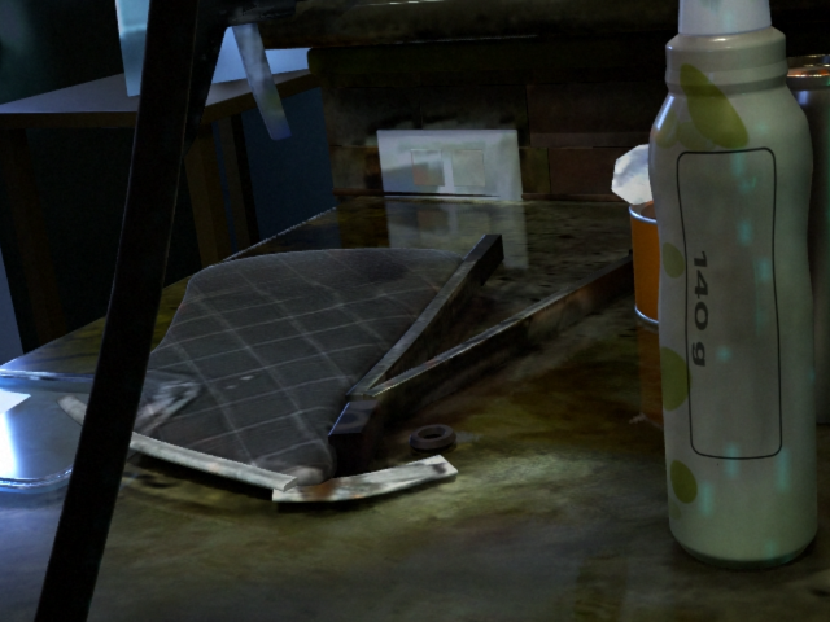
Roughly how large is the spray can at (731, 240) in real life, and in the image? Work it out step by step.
Actual span ≈ 18.2 cm
Edge pixels: (729, 35), (735, 568)
Apparent span = √((735 − 729)² + (568 − 35)²) = 533 px
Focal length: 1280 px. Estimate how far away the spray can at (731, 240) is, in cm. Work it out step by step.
Depth = focal length × actual span ÷ apparent span = 1280 × 18.2 ÷ 533 = 43.7 cm
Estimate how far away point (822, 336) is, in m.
0.540
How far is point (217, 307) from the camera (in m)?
0.761
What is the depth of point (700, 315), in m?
0.423
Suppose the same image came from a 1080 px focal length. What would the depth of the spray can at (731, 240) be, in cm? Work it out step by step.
Depth = focal length × actual span ÷ apparent span = 1080 × 18.2 ÷ 533 = 36.9 cm
